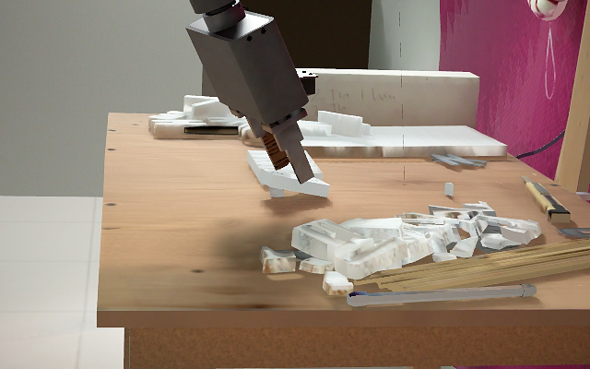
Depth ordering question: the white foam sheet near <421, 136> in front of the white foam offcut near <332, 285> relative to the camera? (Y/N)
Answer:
N
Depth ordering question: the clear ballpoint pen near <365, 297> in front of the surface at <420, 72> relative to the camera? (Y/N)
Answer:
Y
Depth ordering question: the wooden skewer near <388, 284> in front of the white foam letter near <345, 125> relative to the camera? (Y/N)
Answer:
Y
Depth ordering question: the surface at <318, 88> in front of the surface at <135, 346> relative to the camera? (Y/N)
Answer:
N
